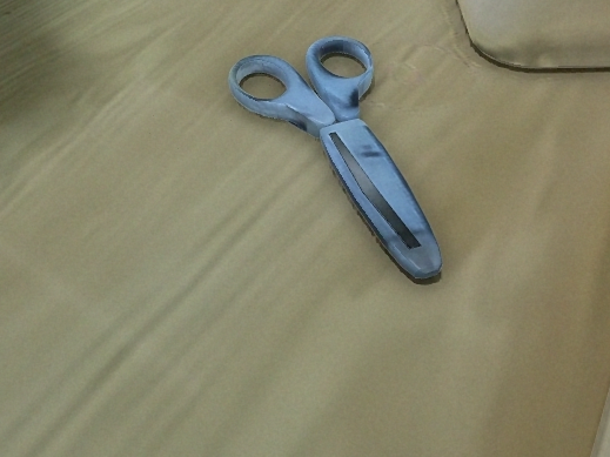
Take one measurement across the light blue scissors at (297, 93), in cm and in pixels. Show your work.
Actual span ≈ 5.5 cm
Edges: (245, 106), (372, 75)
Span in pixels = √((372 − 245)² + (106 − 75)²) = 131 px
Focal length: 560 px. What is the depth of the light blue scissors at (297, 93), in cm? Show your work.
Depth = focal length × actual span ÷ span in pixels = 560 × 5.5 ÷ 131 = 23.5 cm
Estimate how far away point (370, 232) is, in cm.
19.2
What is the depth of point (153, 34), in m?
0.287
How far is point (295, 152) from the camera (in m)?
0.221
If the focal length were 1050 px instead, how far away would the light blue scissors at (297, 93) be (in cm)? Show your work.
Depth = focal length × actual span ÷ span in pixels = 1050 × 5.5 ÷ 131 = 44.1 cm
